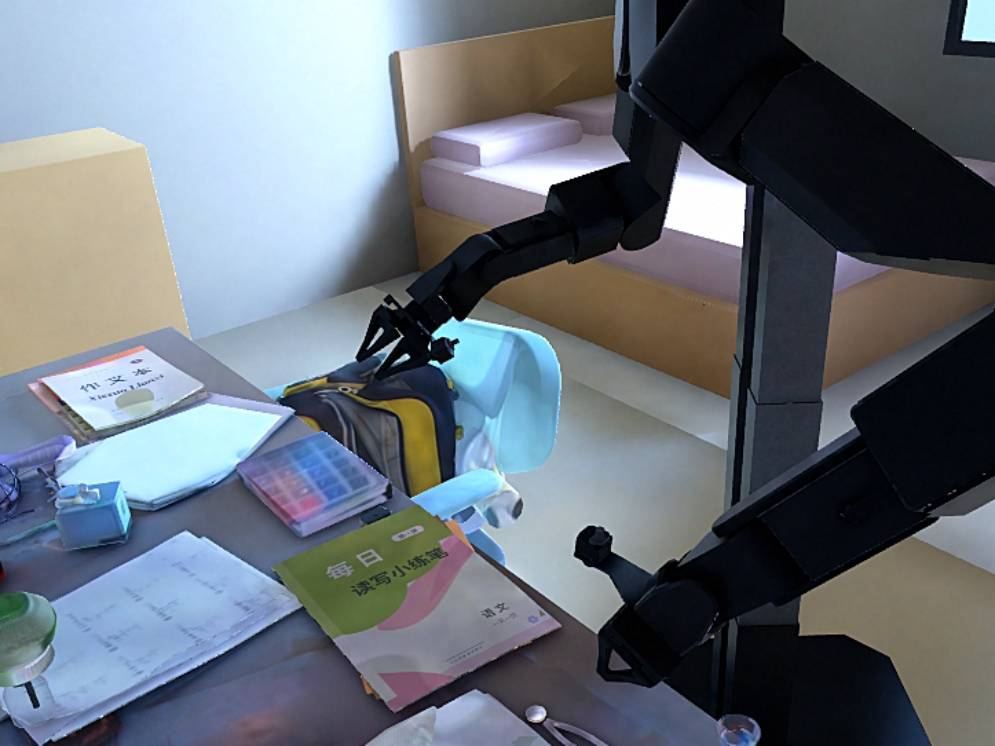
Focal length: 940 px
Planning a pinch grasp on the blue cube-shaped container: how wide is it?
Answer: About 9.3 cm
Measure the bead box @ (306, 493) to the blue cube-shaped container @ (105, 505), straight line.
Answer: About 24.9 cm
camera to the blue cube-shaped container distance pls
Answer: About 119.0 cm
